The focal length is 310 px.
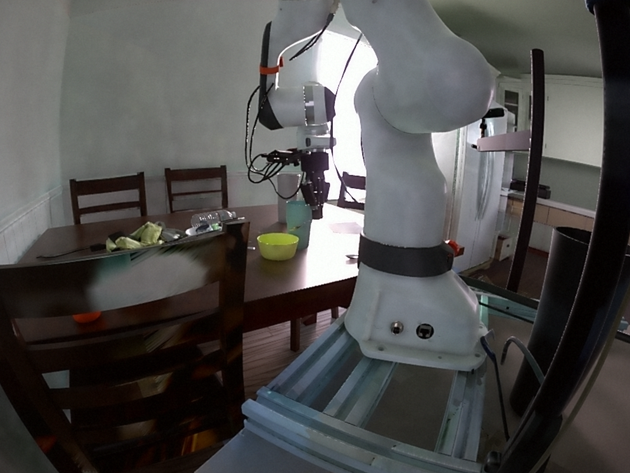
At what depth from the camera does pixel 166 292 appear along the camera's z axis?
1.343 feet

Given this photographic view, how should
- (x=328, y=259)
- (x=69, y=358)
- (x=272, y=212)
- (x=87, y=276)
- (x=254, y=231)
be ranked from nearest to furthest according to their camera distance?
(x=87, y=276) → (x=69, y=358) → (x=328, y=259) → (x=254, y=231) → (x=272, y=212)

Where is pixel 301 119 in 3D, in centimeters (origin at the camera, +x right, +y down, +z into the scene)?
(-3.2, -26.2, 66.1)

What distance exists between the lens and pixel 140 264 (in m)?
0.363

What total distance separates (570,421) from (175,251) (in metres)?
0.462

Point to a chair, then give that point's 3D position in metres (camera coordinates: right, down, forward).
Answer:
(121,396), at (-0.350, 0.285, 0.431)

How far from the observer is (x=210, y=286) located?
674mm

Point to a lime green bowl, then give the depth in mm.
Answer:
[279,248], 837 mm

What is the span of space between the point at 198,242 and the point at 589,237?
0.526m

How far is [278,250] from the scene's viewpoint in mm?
841

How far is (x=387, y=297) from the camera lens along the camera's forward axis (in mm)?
372

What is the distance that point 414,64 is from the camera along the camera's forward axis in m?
0.259

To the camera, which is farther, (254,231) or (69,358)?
(254,231)

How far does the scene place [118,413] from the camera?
56.6 centimetres

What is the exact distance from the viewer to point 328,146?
0.721 metres

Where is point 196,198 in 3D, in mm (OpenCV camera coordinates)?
(-781, -254, 1944)

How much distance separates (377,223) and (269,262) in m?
0.520

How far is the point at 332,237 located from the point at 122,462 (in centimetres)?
96.2

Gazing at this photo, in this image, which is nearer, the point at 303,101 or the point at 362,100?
the point at 362,100
